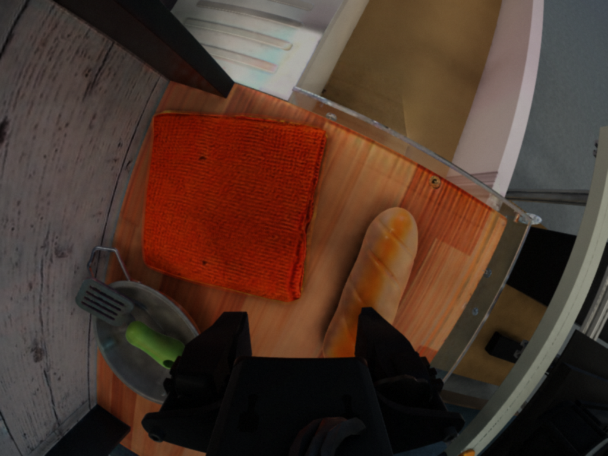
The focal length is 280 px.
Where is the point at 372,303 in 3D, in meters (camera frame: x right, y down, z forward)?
(0.036, 0.039, 0.138)

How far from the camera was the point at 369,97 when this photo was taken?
24.7 cm

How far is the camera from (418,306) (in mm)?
163

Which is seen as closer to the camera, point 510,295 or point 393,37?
point 393,37

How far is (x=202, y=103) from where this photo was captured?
0.156m

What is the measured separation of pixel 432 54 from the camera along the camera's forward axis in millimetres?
233

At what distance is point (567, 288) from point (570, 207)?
2.576 feet

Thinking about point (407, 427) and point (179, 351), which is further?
point (179, 351)

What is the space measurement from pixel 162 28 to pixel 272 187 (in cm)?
10.1

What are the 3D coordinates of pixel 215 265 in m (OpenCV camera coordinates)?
(-0.054, 0.023, 0.163)

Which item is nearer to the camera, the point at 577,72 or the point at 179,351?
the point at 179,351

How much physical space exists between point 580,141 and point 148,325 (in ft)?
3.887

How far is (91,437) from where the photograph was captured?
0.158m

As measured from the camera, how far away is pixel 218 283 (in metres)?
0.161

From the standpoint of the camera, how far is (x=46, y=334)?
0.118 meters

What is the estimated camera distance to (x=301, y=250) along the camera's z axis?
15.7cm

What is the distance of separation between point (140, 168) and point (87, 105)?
0.067 metres

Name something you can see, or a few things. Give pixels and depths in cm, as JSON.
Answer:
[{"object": "orange cloth", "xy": [225, 231], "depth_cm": 16.0}, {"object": "spatula", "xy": [136, 336], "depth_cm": 14.7}]
